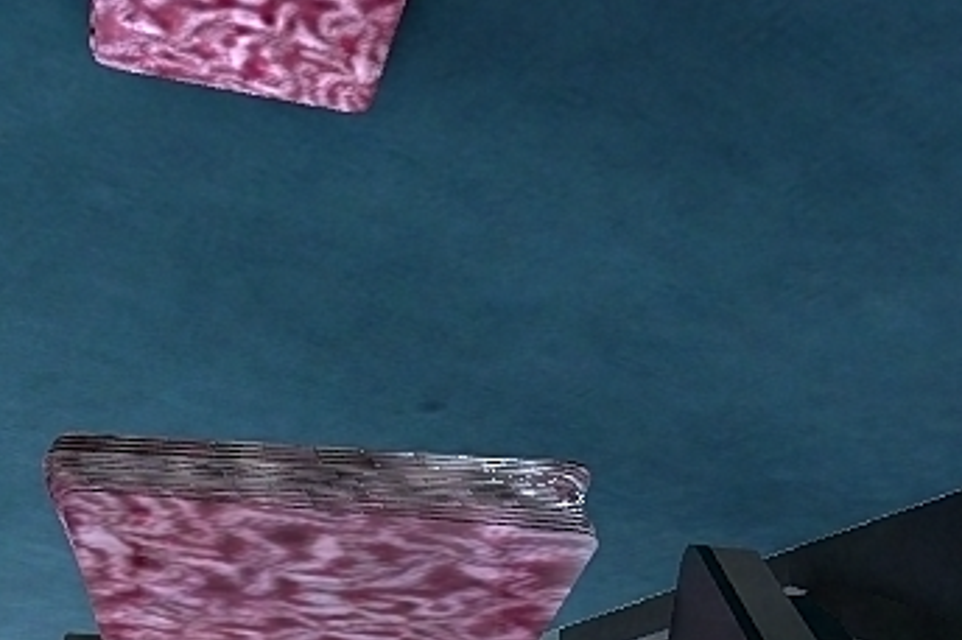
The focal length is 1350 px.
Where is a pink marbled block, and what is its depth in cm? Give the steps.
Location: (342, 588)
Opposite edges: (81, 574), (561, 602)
Span in pixels = sqrt((561 - 81)^2 + (602 - 574)^2) = 481 px
Actual span ≈ 5.7 cm
Depth = focal length * actual span / span in pixels = 1350 * 5.7 / 481 = 16.0 cm
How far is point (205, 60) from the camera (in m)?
0.270
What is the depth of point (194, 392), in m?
0.417
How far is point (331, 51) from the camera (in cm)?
26.6
